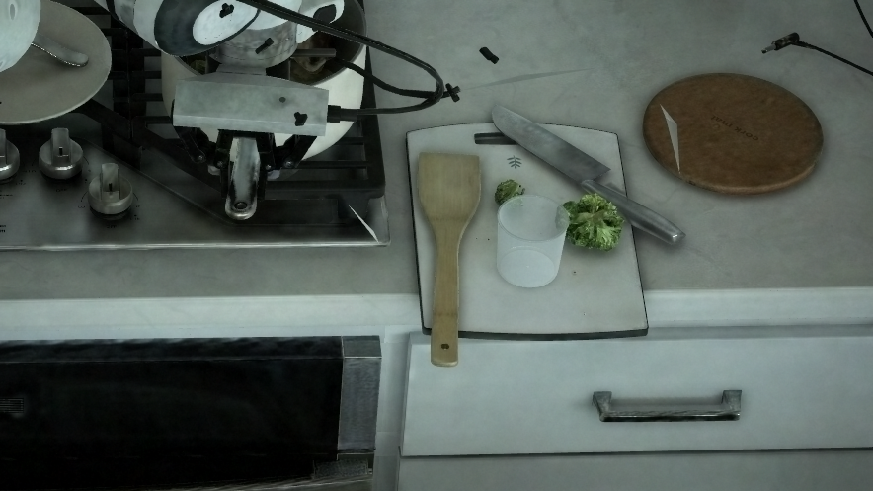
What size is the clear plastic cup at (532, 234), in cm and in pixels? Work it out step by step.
True span ≈ 9.0 cm
Endpoints: (532, 193), (532, 287)
Span in the image = 287 - 193 = 94 px
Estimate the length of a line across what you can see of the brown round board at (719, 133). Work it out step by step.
True span ≈ 18.3 cm
Endpoints: (643, 133), (822, 133)
Span in the image = 822 - 643 = 179 px
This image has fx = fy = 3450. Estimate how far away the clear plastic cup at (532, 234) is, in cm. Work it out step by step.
Distance = focal length · true span / span in the image = 3450 · 9.0 / 94 = 330.3 cm
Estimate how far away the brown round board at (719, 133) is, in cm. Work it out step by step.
Distance = focal length · true span / span in the image = 3450 · 18.3 / 179 = 352.7 cm
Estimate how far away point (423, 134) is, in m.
3.46
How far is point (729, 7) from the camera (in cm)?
366.0
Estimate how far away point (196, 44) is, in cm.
290.2
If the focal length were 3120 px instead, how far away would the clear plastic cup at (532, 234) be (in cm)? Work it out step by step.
Distance = focal length · true span / span in the image = 3120 · 9.0 / 94 = 298.7 cm
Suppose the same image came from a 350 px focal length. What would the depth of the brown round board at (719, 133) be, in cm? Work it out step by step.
Distance = focal length · true span / span in the image = 350 · 18.3 / 179 = 35.8 cm
